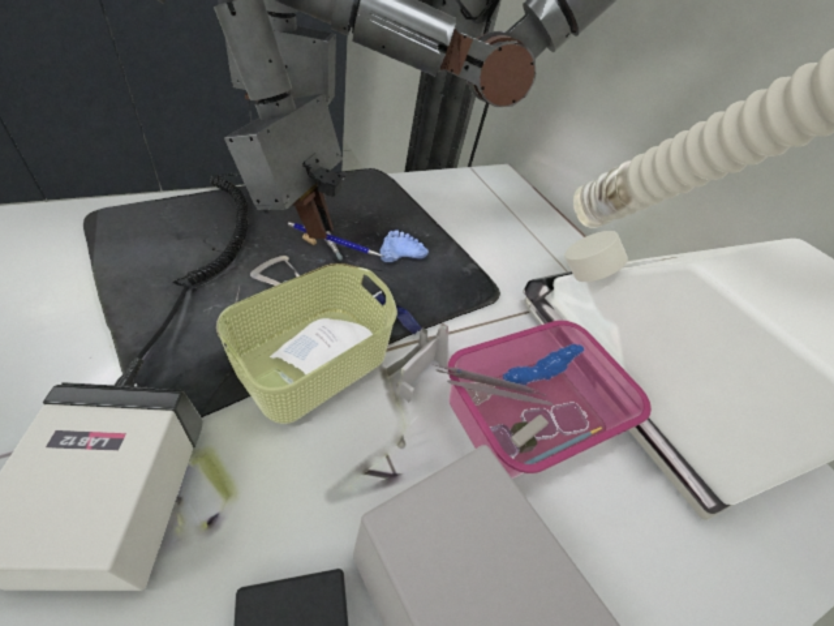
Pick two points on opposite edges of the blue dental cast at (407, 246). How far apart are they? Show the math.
Physical size ≈ 6.7 cm
Edges: (382, 246), (423, 246)
Size in the image = 423 - 382 = 41 px
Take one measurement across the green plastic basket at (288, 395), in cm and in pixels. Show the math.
Physical size ≈ 18.0 cm
Edges: (237, 376), (393, 298)
Size in the image = √((393 - 237)² + (376 - 298)²) = 174 px
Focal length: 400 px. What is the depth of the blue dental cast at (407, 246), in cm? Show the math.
Distance from the camera = focal length · physical size / size in the image = 400 · 6.7 / 41 = 65.4 cm
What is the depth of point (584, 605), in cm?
25.6
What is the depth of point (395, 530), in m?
0.27
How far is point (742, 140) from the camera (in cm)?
36.4
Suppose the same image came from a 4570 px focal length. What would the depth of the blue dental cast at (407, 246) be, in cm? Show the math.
Distance from the camera = focal length · physical size / size in the image = 4570 · 6.7 / 41 = 746.8 cm
